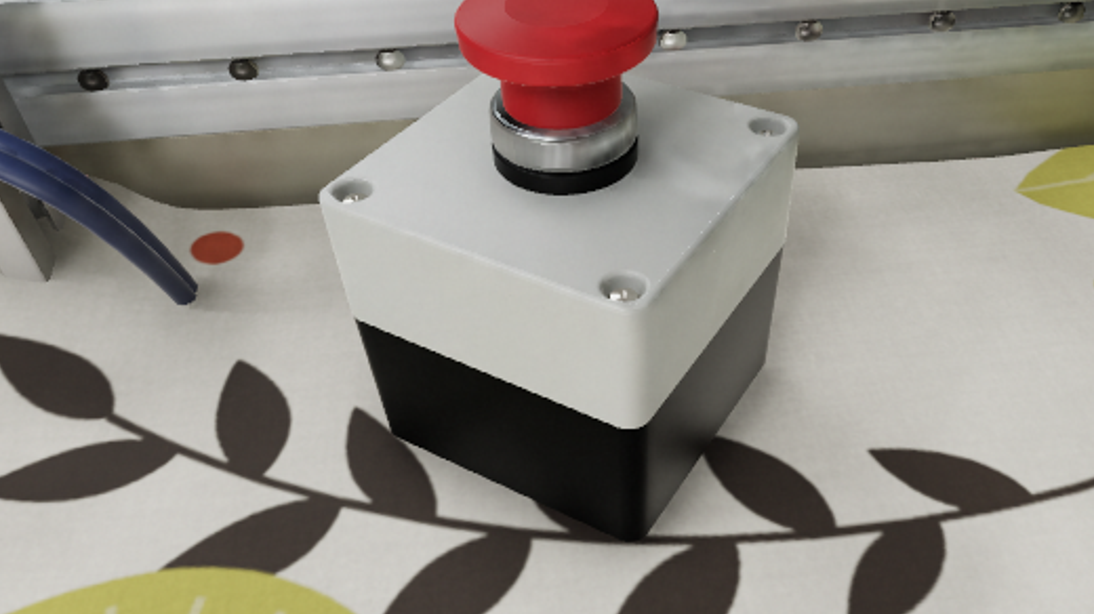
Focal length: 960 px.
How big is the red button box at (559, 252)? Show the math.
Actual size ≈ 9.9 cm
Opposite edges: (424, 449), (674, 86)
Size in pixels = sqrt((674 - 424)^2 + (449 - 86)^2) = 441 px
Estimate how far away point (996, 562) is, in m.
0.205
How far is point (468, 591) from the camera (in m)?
0.202
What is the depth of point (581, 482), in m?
0.201
